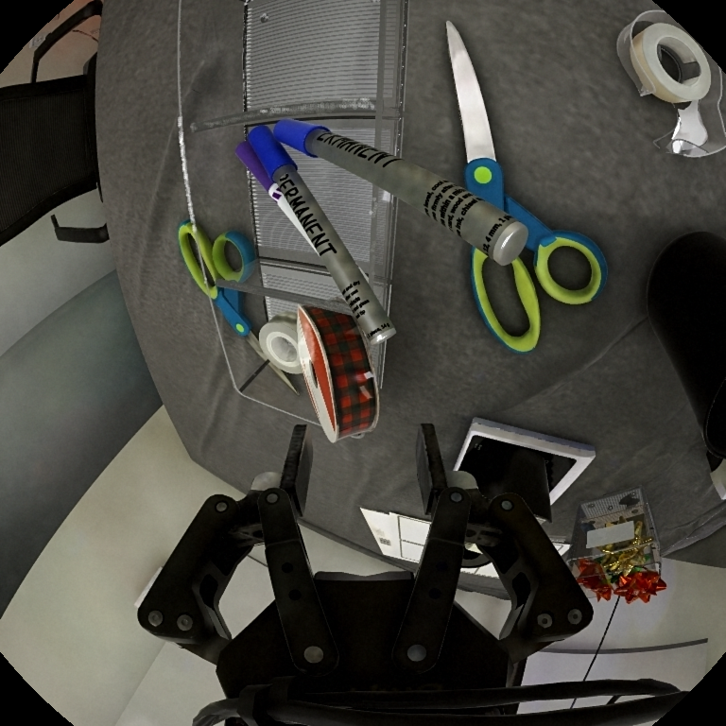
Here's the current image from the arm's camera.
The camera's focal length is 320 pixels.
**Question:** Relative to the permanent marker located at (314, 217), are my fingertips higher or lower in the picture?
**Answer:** Lower

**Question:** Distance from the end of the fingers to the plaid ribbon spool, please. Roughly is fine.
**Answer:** 5 centimetres

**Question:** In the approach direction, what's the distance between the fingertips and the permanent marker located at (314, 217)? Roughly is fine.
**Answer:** 6 centimetres

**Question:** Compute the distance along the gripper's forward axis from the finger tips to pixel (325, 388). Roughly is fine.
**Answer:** 4 centimetres

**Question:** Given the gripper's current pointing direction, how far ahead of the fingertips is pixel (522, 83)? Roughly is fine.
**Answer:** 6 centimetres

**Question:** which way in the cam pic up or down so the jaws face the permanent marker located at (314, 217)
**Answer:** Up

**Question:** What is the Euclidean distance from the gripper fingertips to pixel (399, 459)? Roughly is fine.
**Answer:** 21 centimetres

